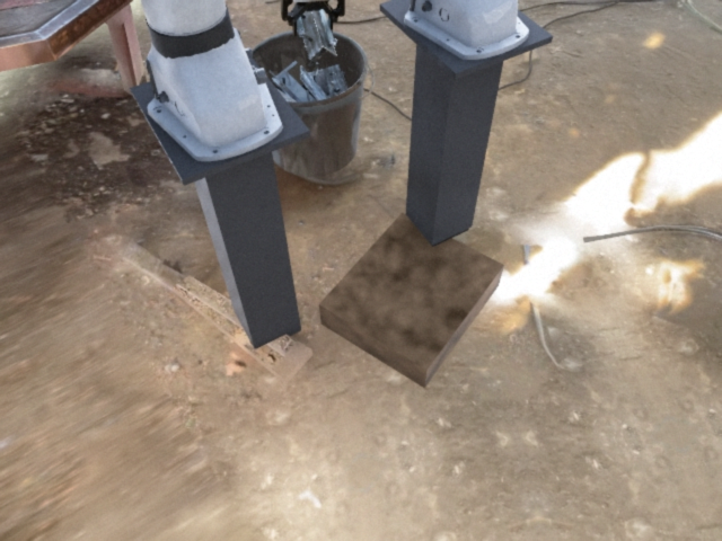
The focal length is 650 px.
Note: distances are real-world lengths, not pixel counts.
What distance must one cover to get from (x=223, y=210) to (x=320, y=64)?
2.842 ft

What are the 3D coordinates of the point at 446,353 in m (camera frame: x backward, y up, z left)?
(-1.399, -0.180, -0.184)

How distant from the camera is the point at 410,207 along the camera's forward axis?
151.6 centimetres

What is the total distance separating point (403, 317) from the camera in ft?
4.58

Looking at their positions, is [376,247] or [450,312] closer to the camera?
[450,312]

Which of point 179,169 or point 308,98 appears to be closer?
point 179,169

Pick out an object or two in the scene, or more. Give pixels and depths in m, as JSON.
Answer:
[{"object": "metal bracket", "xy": [296, 88], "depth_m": 1.730}]

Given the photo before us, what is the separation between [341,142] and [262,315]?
22.78 inches

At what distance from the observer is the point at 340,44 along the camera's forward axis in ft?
5.63

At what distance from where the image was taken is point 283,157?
1.73 metres

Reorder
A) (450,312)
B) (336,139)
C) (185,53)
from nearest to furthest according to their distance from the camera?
(185,53) < (450,312) < (336,139)

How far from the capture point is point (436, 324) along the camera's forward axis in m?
1.38

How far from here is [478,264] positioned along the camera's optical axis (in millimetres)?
1478

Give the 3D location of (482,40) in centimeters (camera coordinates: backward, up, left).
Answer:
(-105.0, 37.5, -19.7)

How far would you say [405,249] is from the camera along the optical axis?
4.943 ft

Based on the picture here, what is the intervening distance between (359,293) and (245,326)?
258mm

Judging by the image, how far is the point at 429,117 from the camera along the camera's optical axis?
1.25 m

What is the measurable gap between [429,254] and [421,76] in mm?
435
